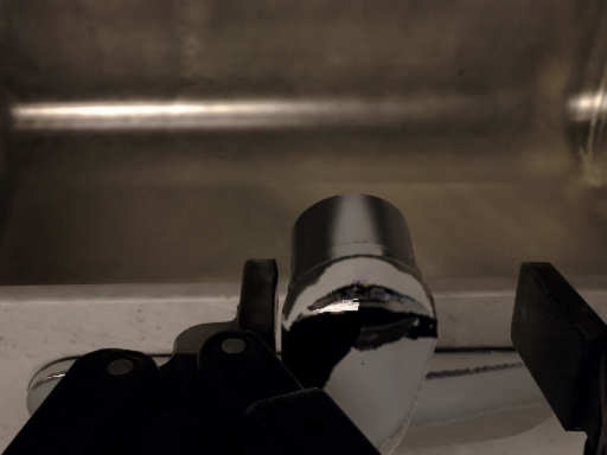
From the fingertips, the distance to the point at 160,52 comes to 27 centimeters.
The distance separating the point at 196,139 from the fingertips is 26 centimeters.
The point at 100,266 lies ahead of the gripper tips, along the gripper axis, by 15 centimeters.
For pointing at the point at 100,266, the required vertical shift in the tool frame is down.
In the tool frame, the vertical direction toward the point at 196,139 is down.
